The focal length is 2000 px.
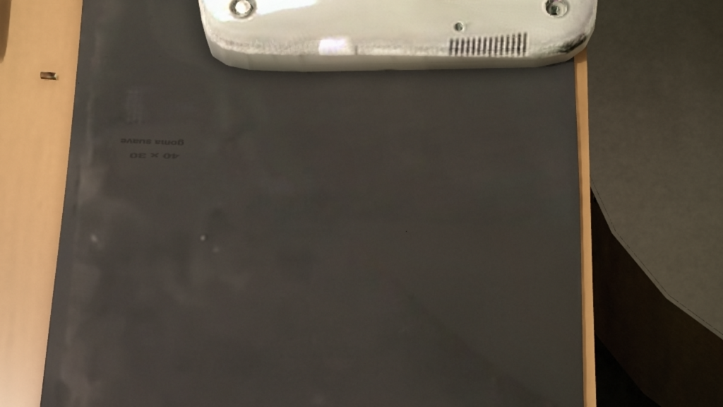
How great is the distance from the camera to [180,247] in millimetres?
1014

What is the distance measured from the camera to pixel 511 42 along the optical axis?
102.9cm

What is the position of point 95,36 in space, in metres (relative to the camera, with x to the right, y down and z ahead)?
(-0.142, -0.089, 1.067)

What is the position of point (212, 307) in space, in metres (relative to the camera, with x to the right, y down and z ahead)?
(-0.074, 0.052, 1.000)

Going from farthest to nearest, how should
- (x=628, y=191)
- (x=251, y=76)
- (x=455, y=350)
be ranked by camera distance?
(x=628, y=191), (x=251, y=76), (x=455, y=350)

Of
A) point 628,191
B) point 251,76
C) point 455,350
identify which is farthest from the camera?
point 628,191

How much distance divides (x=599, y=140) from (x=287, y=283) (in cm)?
57.2

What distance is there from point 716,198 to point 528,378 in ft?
1.844

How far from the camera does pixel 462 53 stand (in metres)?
1.033

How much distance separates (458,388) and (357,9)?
8.04 inches

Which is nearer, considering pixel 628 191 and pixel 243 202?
pixel 243 202

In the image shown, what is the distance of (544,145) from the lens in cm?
102.7

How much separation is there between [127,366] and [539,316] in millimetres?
205

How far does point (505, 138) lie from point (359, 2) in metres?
0.103

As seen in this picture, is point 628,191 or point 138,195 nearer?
point 138,195

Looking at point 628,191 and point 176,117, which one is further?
point 628,191

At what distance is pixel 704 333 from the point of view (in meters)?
1.469

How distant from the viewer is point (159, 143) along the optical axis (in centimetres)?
103.9

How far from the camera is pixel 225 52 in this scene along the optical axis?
3.419 ft

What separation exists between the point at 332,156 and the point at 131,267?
0.387 feet

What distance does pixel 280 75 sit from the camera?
1051mm

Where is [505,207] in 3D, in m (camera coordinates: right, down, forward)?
(0.073, 0.002, 1.014)

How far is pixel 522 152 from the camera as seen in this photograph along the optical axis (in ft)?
3.365
